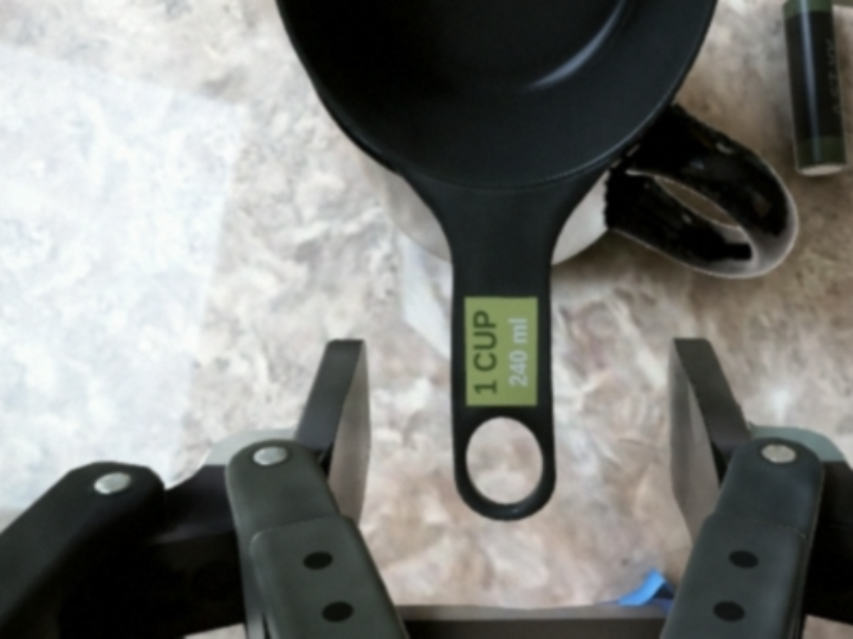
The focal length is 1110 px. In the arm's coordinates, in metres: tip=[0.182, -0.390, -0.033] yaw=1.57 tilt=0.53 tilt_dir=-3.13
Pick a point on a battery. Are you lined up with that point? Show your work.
Battery: at (811, 12)
Where the gripper would land: (522, 394)
Offset right in the picture ~ 0.081 m
Offset up in the picture ~ 0.109 m
Picture right, in the arm's axes = (cos(yaw), sin(yaw)) = (cos(1.57), sin(1.57)) = (0.001, 1.000)
Picture up, in the arm's axes = (-sin(yaw), cos(yaw)) = (-1.000, 0.001)
Move = offset right * picture right + offset up * picture up = 0.081 * (0.001, 1.000) + 0.109 * (-1.000, 0.001) = (-0.109, 0.081) m
Target = tip + move = (0.182, -0.390) + (-0.109, 0.081) = (0.073, -0.309) m
Distance to move = sqrt((-0.109)**2 + 0.081**2) = 0.136 m
Lined up (within 0.02 m)? 0.136 >= 0.02, so no
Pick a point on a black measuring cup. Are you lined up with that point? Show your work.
Black measuring cup: at (529, 83)
Where the gripper would land: (522, 394)
Offset right in the picture ~ 0.002 m
Offset up in the picture ~ 0.067 m
Picture right, in the arm's axes = (cos(yaw), sin(yaw)) = (cos(1.57), sin(1.57)) = (0.001, 1.000)
Picture up, in the arm's axes = (-sin(yaw), cos(yaw)) = (-1.000, 0.001)
Move = offset right * picture right + offset up * picture up = 0.002 * (0.001, 1.000) + 0.067 * (-1.000, 0.001) = (-0.067, 0.002) m
Target = tip + move = (0.182, -0.390) + (-0.067, 0.002) = (0.115, -0.388) m
Distance to move = sqrt((-0.067)**2 + 0.002**2) = 0.067 m
Lined up (within 0.02 m)? 0.067 >= 0.02, so no
